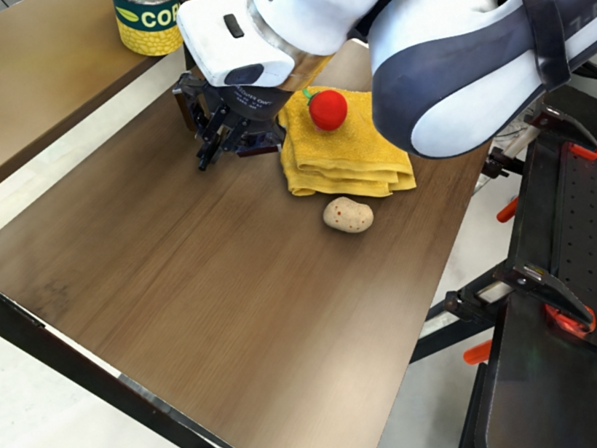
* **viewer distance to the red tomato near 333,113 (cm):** 51.0
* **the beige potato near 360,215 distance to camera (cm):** 47.2
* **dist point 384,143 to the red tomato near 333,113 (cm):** 9.2
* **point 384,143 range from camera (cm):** 55.6
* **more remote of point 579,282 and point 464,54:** point 579,282
